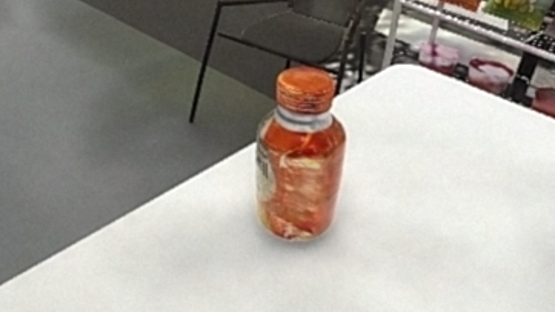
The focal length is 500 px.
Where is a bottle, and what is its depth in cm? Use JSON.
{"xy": [303, 174], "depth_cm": 34.6}
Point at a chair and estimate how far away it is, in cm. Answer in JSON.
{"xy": [299, 31], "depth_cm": 181.1}
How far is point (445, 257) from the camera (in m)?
0.398
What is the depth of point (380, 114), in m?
0.559
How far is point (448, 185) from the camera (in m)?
0.470
